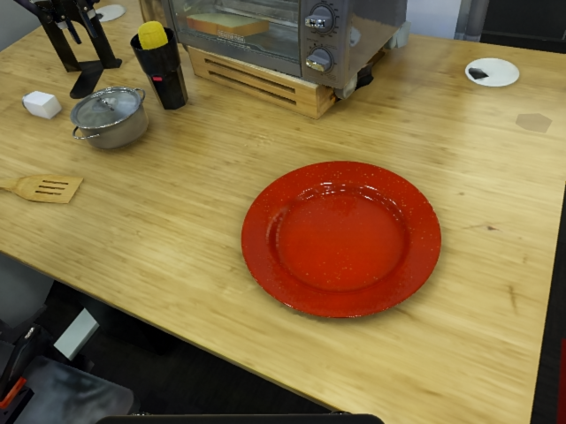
Seen from the camera, the wooden slotted spatula at (19,187) lies at a depth of 72.8 cm.
Seen from the camera, the wooden slotted stand at (318,102) lies at a depth of 75.2 cm.
Seen from the camera, the small white container at (39,106) lies at a depth of 84.4 cm.
Seen from the camera, the white grommet cover at (507,71) lies at a depth of 80.6 cm.
Seen from the camera, the pot lid at (109,103) lies at a depth of 77.6 cm.
Seen from the camera, the red plate at (322,241) lies at a depth of 60.1 cm.
The white grommet cover at (507,71) lies at a distance from the silver metal container at (130,129) of about 67.4 cm.
The image puts the black cup at (161,75) at a depth of 77.5 cm.
